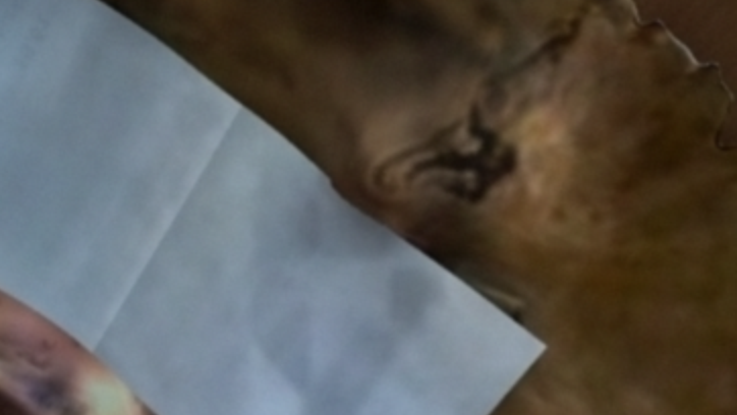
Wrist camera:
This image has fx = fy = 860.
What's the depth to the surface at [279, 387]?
214 millimeters
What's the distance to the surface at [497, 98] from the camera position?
180 millimeters
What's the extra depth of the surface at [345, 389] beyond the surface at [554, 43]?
34 millimeters
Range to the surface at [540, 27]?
177 millimeters
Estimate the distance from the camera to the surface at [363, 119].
196 millimeters
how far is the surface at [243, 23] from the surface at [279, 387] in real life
89 millimeters
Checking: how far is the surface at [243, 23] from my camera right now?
213 millimeters
